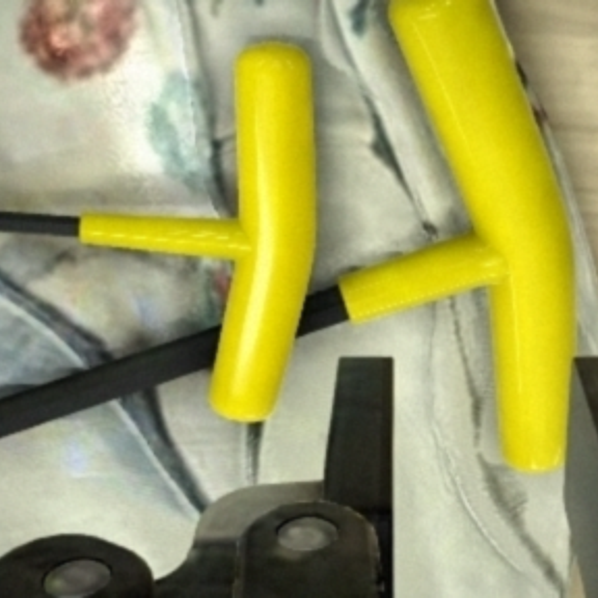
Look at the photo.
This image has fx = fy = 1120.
- Work out how much the end effector should move sideways and vertically to point at the yellow hex key at (x=511, y=200).
- 0.5 inches to the right and 0.0 inches up
- From the tips of the fingers, how far is it to the small yellow hex key at (x=277, y=279)?
- Approximately 3.6 inches
- From the wrist cam's point of view, where is point (x=34, y=470) relative to the gripper's aim, horizontally and vertically?
- 3.7 inches to the left and 2.6 inches down
- tool tip to point (x=459, y=264), distance please
- Approximately 4.1 inches
- Would the gripper still be short of the yellow hex key at (x=511, y=200) after advancing 2 inches in the direction it points? Reply YES or NO.
- YES
- How far must you still advance to be level with point (x=34, y=470)?
- Approximately 4.0 inches
